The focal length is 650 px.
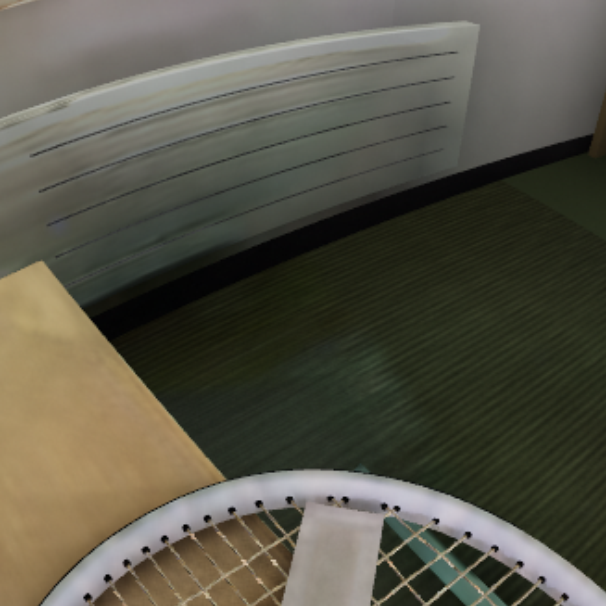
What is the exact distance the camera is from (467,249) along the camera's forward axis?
6.189 ft

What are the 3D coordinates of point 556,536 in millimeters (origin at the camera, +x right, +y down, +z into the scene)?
(491, 433, 1116)

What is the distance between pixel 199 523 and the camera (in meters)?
0.275

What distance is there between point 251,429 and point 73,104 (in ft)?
2.431

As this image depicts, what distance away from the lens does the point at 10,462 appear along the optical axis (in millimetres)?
314

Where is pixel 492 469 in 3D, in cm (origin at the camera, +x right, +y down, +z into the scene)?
(38.6, 33.1, 124.5)

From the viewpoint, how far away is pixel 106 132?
3.946 ft

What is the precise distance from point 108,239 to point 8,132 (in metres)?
0.340

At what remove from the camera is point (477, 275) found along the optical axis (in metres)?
1.782

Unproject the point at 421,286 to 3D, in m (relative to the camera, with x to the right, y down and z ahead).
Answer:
(0.316, -0.049, 1.729)

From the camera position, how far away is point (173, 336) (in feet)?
5.103

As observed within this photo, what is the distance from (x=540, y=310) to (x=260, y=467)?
895 millimetres

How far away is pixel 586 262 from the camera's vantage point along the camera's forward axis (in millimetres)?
1877

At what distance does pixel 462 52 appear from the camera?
1700 millimetres

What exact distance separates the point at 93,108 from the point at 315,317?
2.453 ft

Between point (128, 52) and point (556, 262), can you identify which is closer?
point (128, 52)

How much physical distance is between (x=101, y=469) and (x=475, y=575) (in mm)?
937

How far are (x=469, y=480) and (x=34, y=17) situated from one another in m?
1.216

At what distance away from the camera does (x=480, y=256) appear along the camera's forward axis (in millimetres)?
1859
